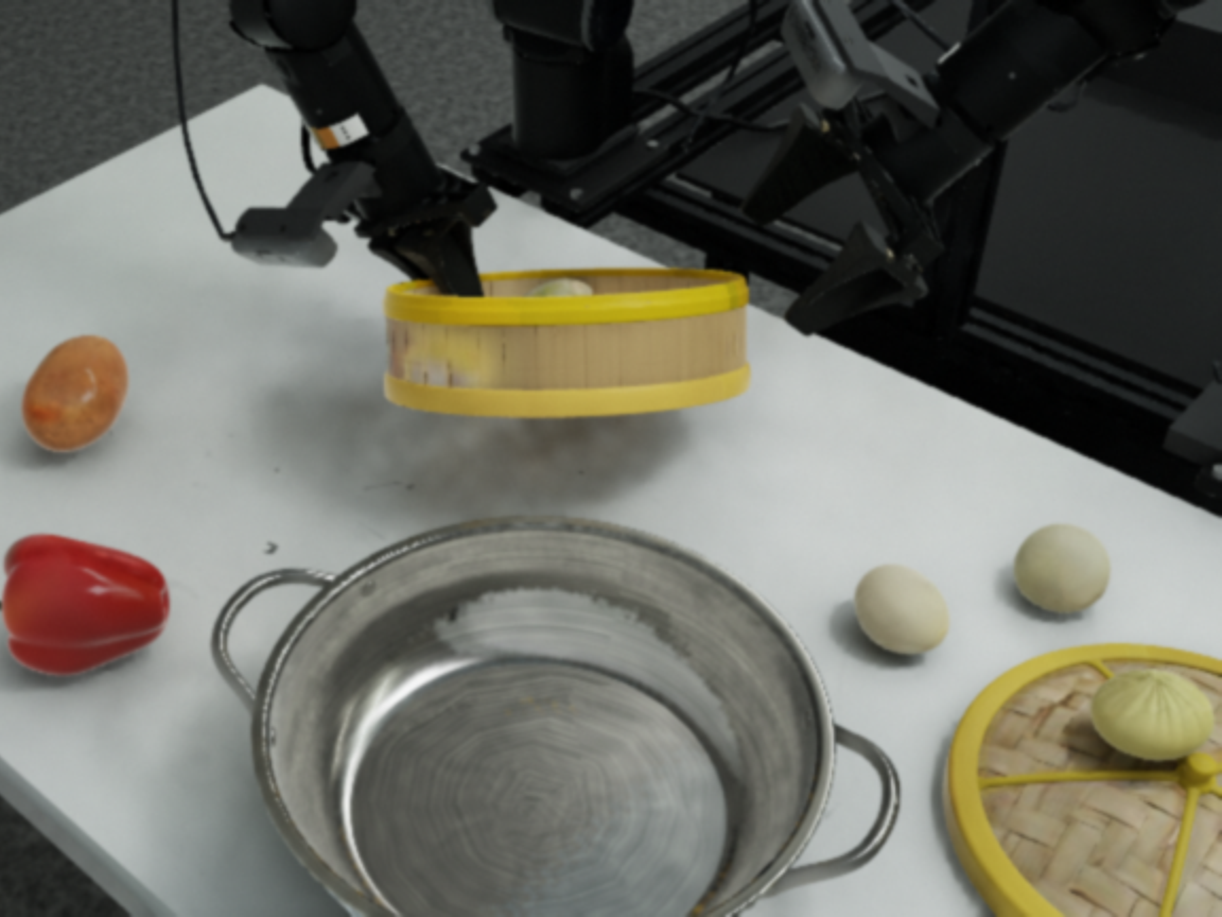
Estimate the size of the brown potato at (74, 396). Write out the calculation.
Real span ~ 8.5 cm
Endpoints: (32, 439), (120, 350)
Span in pixels = sqrt((120 - 32)**2 + (439 - 350)**2) = 125 px
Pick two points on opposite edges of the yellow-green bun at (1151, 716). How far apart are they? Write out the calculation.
Real span ~ 4.4 cm
Endpoints: (1151, 669), (1151, 759)
Span in pixels = 759 - 669 = 90 px
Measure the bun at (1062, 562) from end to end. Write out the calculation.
Real span ~ 4.9 cm
Endpoints: (1062, 524), (1062, 613)
Span in pixels = 613 - 524 = 89 px
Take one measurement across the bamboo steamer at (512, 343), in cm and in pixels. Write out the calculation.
Real span ~ 20.8 cm
Endpoints: (386, 347), (746, 338)
Span in pixels = sqrt((746 - 386)**2 + (347 - 338)**2) = 360 px
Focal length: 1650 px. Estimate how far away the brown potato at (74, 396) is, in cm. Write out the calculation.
Distance from the camera = focal length * real span / span in pixels = 1650 * 8.5 / 125 = 112.2 cm
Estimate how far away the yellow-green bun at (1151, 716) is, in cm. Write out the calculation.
Distance from the camera = focal length * real span / span in pixels = 1650 * 4.4 / 90 = 80.7 cm
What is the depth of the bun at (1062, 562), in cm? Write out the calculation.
Distance from the camera = focal length * real span / span in pixels = 1650 * 4.9 / 89 = 90.8 cm
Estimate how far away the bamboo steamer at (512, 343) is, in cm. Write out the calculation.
Distance from the camera = focal length * real span / span in pixels = 1650 * 20.8 / 360 = 95.3 cm
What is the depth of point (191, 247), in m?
1.25
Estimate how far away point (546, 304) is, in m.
0.90
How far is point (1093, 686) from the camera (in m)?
0.86
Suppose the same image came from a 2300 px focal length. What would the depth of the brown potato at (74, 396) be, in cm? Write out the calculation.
Distance from the camera = focal length * real span / span in pixels = 2300 * 8.5 / 125 = 156.4 cm
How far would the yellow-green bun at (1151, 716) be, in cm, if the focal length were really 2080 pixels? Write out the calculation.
Distance from the camera = focal length * real span / span in pixels = 2080 * 4.4 / 90 = 101.7 cm
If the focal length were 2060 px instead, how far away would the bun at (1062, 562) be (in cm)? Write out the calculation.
Distance from the camera = focal length * real span / span in pixels = 2060 * 4.9 / 89 = 113.4 cm
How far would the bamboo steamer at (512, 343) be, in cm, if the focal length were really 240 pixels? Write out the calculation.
Distance from the camera = focal length * real span / span in pixels = 240 * 20.8 / 360 = 13.9 cm
